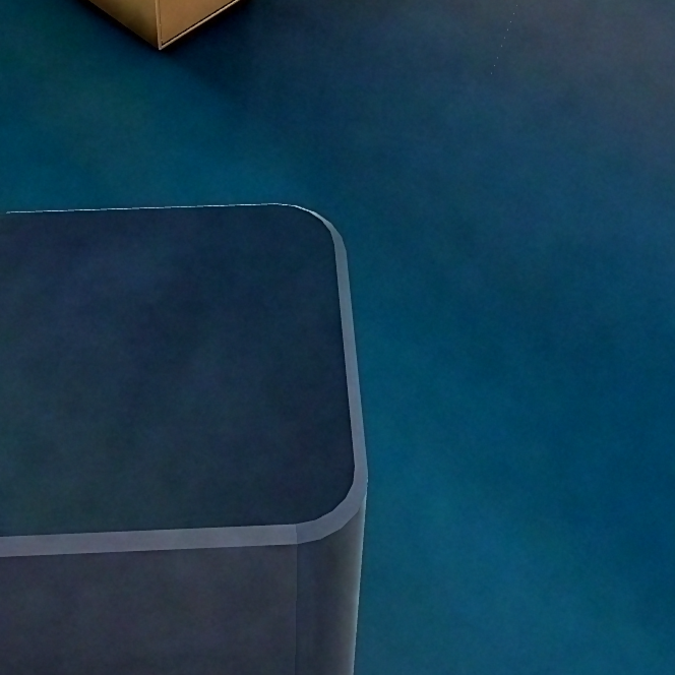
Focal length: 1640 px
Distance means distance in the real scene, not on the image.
(1) Measure pixel 210,564 to pixel 4,13, straight line. No need to be exact.
Solution: 19 in or so.
(2) Measure pixel 266,206 to the dark grey speaker tower at 164,604, straight line. No need to be exact.
Solution: 4 in or so.
(3) Measure pixel 640,445 to pixel 66,427, straight line. No need to be exact.
Solution: 12 in or so.
(4) Measure pixel 305,651 to pixel 177,527, straight line. No need to be exact.
Solution: 2 in or so.
(5) From this vantage point, how far off is the dark grey speaker tower at 164,604? No need to be exact.
Solution: I'd estimate 14 in.
(6) How far back from the lens is pixel 305,651? No need to be exact.
Solution: Roughly 15 in.
(7) Give the depth of pixel 266,206 relative to the camera. No need to be exact.
Solution: I'd say 16 in.
